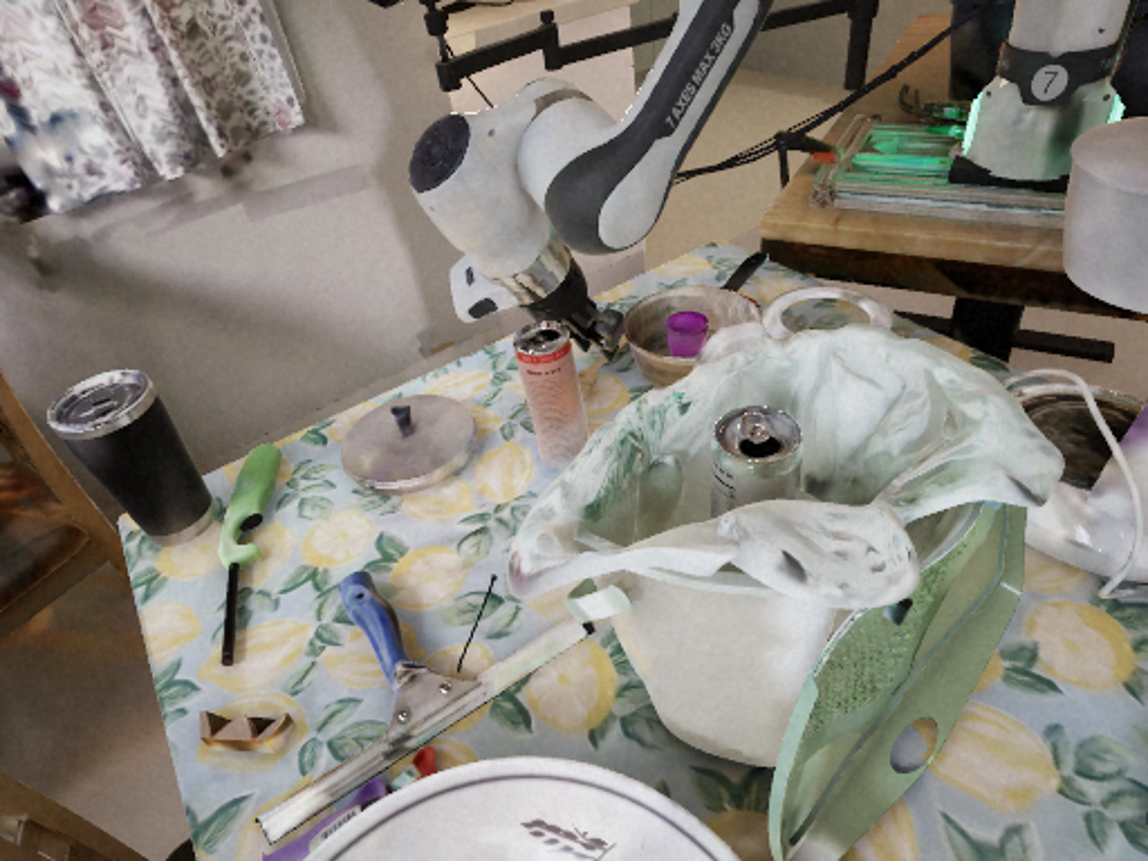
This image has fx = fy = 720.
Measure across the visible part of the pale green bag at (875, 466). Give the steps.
Actual size ≈ 25.8 cm
Endpoints: (576, 458), (1062, 472)
Size in the image = √((1062 - 576)² + (472 - 458)²) = 486 px
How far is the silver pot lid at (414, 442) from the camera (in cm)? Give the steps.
Actual size ≈ 14.9 cm
Endpoints: (343, 466), (474, 422)
Size in the image = √((474 - 343)² + (466 - 422)²) = 138 px
Distance from the camera = focal length × actual size / size in the image = 720 × 14.9 / 138 = 77.7 cm
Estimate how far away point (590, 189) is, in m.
0.556
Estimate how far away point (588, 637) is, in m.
0.602
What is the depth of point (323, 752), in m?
0.555
